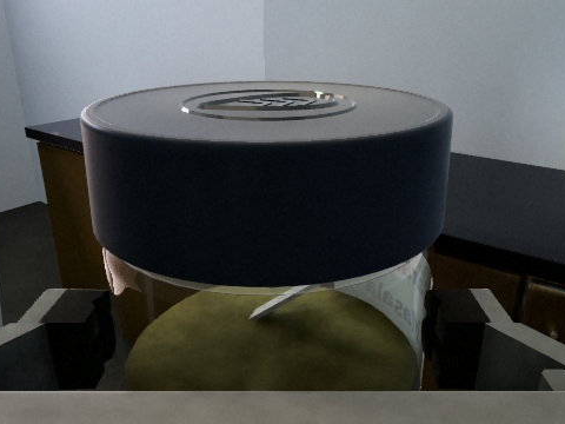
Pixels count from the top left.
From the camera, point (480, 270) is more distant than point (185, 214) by 945 mm.
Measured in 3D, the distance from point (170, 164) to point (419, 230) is 51 mm.
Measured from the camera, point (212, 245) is 94 mm away.
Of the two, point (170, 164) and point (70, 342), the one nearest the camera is point (170, 164).
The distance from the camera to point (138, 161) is 94 mm.
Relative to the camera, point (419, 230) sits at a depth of 106 mm.
